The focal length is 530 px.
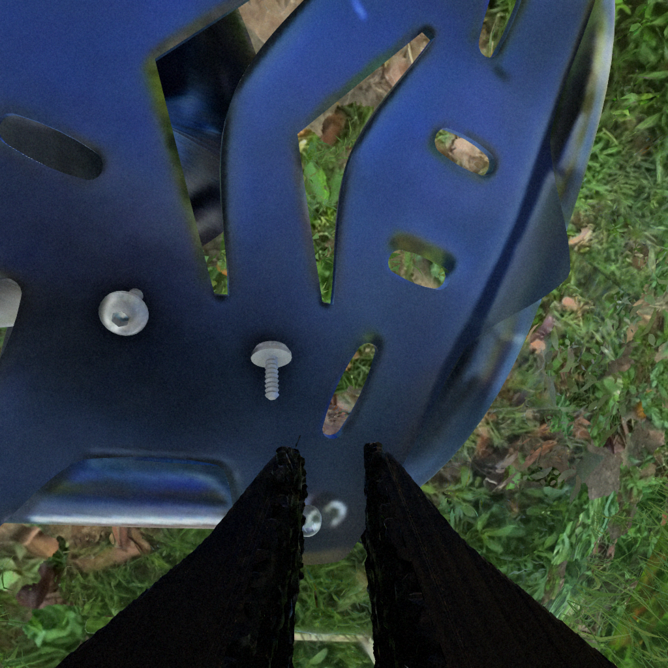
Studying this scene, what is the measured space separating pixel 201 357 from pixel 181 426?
0.81 inches

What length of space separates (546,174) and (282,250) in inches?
3.55

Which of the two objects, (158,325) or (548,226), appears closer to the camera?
(158,325)

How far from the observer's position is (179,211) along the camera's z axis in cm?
13.7

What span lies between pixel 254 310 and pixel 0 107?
0.248 feet

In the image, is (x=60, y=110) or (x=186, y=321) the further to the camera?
(x=186, y=321)

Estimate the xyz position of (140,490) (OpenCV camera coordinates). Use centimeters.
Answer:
(-5.6, 4.5, 15.2)

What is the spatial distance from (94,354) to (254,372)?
0.140ft

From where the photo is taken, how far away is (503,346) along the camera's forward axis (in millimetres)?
178

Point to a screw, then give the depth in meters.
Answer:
(132, 310), 0.123 meters

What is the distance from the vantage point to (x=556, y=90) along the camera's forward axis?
0.165 metres

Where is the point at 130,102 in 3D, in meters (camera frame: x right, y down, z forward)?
(-0.049, -0.056, 0.128)

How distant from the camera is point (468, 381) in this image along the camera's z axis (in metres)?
0.178

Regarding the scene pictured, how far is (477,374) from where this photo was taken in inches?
7.01

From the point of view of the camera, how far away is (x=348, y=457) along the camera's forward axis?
6.65 inches

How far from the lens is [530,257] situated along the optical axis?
0.175 meters

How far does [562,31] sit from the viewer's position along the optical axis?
0.161 m
